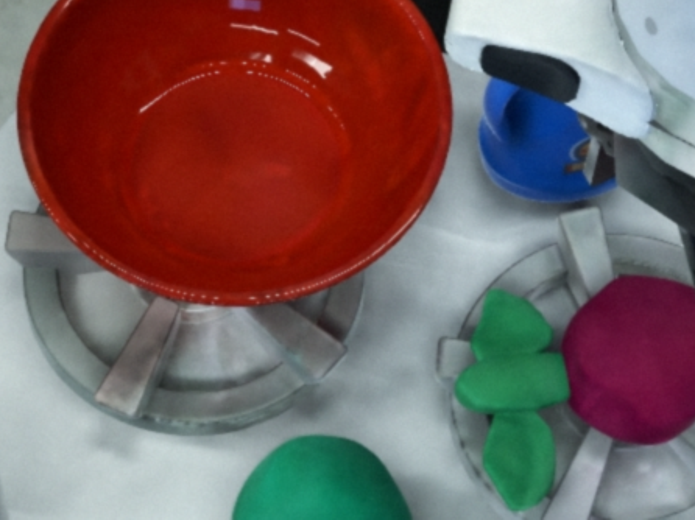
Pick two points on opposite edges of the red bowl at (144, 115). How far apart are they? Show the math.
Physical span ≈ 16.0 cm
Edge pixels: (17, 113), (453, 113)
Apparent span = 453 − 17 = 436 px
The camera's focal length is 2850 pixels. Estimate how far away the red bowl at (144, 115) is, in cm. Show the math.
Depth = focal length × physical span / apparent span = 2850 × 16.0 / 436 = 104.6 cm
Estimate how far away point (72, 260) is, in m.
1.079
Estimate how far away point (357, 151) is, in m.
1.093
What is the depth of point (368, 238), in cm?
105.2
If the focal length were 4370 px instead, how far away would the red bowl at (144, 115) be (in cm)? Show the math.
Depth = focal length × physical span / apparent span = 4370 × 16.0 / 436 = 160.4 cm
